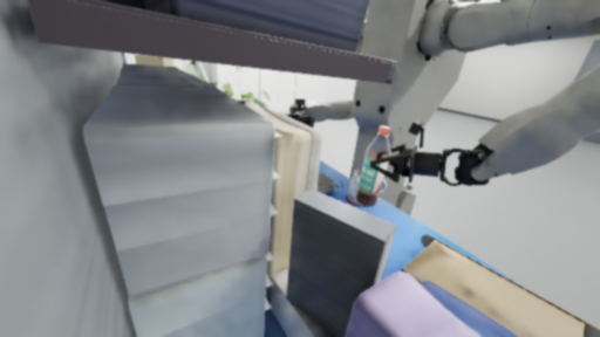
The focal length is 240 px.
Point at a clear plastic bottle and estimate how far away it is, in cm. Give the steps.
Location: (369, 178)
Opposite edges: (363, 206), (383, 134)
Span in the image = √((383 - 363)² + (206 - 134)²) = 75 px
Actual span ≈ 20.6 cm
Depth = focal length · actual span / span in the image = 240 · 20.6 / 75 = 65.9 cm
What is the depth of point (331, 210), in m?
0.297
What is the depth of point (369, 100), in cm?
88.5
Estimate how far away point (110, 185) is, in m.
0.207
